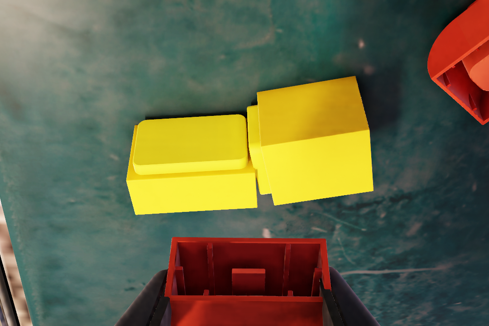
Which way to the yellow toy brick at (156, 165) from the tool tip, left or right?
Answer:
In this image, the yellow toy brick at (156, 165) sits on the gripper's left.
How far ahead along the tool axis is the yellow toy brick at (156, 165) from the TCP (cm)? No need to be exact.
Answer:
The fingertips would draw level with the yellow toy brick at (156, 165) after a forward move of 9 centimeters.
